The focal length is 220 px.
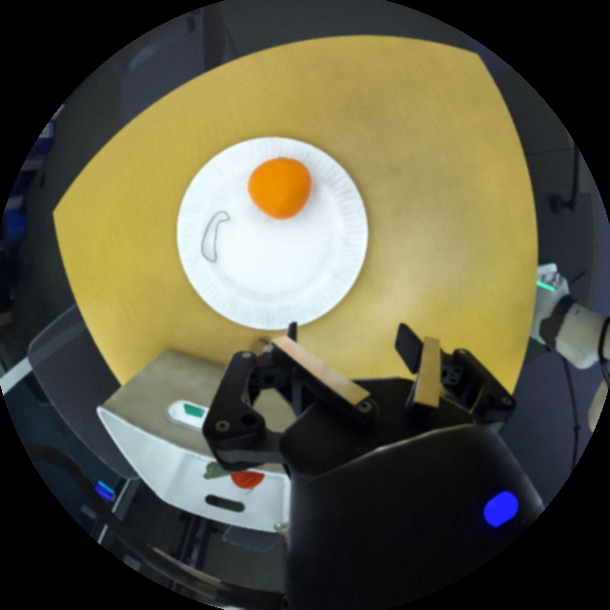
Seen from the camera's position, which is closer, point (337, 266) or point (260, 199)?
point (260, 199)

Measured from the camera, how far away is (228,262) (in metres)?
0.252

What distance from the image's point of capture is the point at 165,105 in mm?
168

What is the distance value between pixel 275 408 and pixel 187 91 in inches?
17.87

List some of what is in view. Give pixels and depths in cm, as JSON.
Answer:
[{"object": "orange fruit", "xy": [284, 195], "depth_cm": 17.0}]

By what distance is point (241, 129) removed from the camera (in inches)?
7.63

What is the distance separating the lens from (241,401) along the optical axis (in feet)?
0.255

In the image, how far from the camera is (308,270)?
0.835ft

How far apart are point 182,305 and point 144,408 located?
151mm

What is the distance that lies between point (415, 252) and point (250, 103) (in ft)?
0.927

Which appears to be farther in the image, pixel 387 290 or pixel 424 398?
pixel 387 290

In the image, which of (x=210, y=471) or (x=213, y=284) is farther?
(x=210, y=471)

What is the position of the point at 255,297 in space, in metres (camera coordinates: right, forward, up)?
(-0.060, 0.263, 0.009)

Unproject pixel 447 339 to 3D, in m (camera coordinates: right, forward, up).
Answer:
(0.225, 0.289, -0.055)

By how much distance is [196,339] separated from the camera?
295 mm

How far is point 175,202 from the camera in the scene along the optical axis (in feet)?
0.740

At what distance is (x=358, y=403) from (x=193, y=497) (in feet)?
1.846

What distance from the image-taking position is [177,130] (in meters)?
0.187
